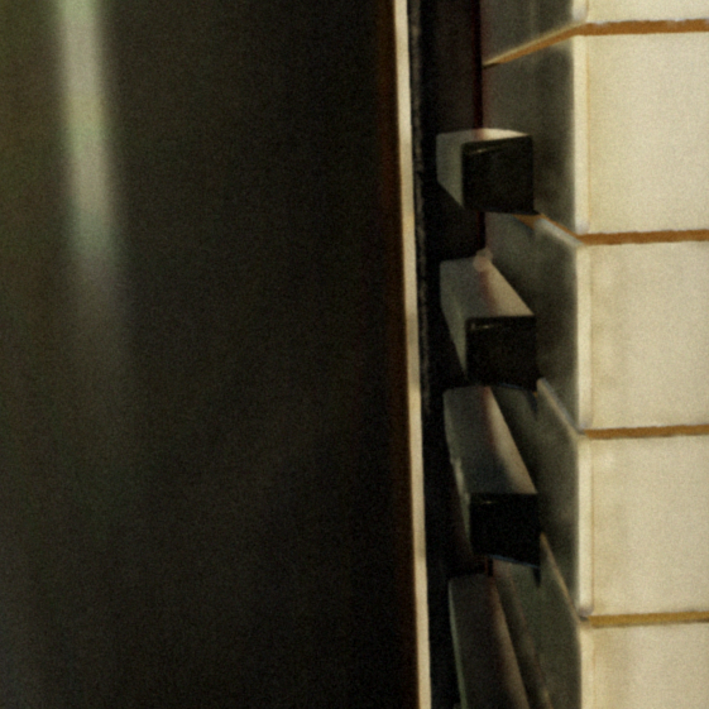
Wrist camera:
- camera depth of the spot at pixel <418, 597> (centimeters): 16
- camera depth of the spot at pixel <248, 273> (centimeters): 15
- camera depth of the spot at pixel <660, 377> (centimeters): 19
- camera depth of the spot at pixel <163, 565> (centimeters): 16
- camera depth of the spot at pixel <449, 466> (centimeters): 34
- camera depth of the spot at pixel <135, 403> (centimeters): 15
